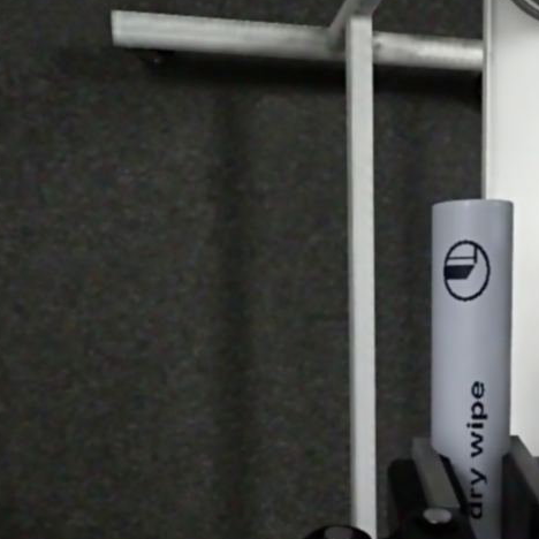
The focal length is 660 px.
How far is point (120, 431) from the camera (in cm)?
89.1
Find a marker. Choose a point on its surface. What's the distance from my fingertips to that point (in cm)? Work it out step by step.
Where the fingertips would meet: at (464, 473), depth ≈ 16.7 cm
Marker: at (473, 287), depth ≈ 14.7 cm
Forward = object depth - fingertip depth = 14.7 - 16.7 = -2.0 cm
Right of the fingertips ≈ -0.2 cm
Down from the fingertips ≈ -4.5 cm
Straight-line distance = sqrt(forward^2 + right^2 + down^2) = sqrt((-2.0)^2 + (-0.2)^2 + (-4.5)^2) = 4.9 cm
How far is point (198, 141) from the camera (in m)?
0.889
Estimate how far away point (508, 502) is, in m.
0.147
